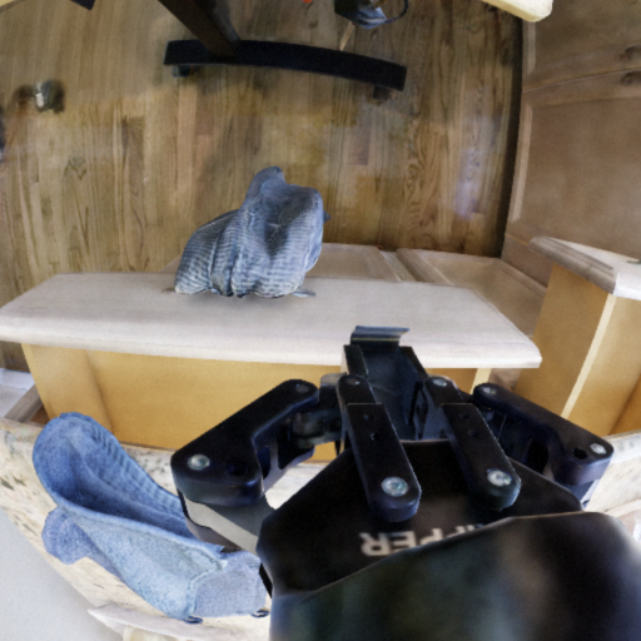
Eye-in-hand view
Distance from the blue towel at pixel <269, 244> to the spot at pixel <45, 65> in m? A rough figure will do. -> 1.34 m.
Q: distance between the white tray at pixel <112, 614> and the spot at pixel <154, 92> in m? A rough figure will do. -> 1.26 m.
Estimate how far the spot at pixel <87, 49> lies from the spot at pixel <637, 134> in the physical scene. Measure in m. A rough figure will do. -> 1.50 m.
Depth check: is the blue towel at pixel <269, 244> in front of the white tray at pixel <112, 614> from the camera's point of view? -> Yes.
